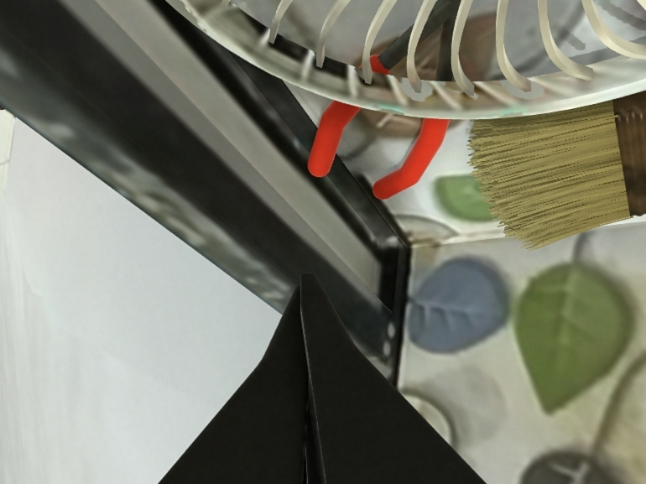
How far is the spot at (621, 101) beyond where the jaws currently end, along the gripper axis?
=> 7.0 cm or so.
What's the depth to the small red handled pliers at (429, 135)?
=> 18.9 cm from the camera.
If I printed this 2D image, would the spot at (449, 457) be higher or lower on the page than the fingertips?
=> In the 2D image, the spot at (449, 457) appears lower than the fingertips.
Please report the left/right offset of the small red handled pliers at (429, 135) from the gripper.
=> Close to 4.4 cm right.
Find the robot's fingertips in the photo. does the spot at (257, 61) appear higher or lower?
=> In the photo, the spot at (257, 61) appears higher than the robot's fingertips.
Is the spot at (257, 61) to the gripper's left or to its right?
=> For the spot at (257, 61), it's left.
